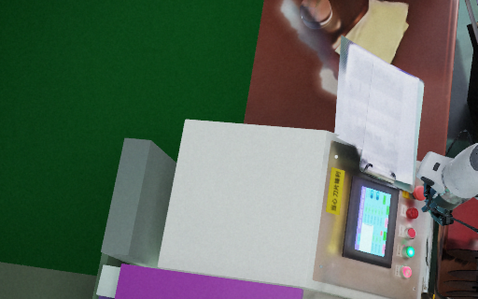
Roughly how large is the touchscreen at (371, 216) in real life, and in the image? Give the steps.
Actual size ≈ 20.1 cm
Endpoints: (366, 262), (376, 182)
Size in the image = √((376 − 366)² + (262 − 182)²) = 81 px
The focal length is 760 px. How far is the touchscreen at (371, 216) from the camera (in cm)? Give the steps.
Depth = focal length × actual size / size in the image = 760 × 20.1 / 81 = 188.6 cm
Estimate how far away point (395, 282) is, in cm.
187.6
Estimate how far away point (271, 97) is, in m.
2.49
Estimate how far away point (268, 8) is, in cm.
259.1
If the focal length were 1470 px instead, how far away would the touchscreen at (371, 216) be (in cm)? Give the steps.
Depth = focal length × actual size / size in the image = 1470 × 20.1 / 81 = 364.8 cm
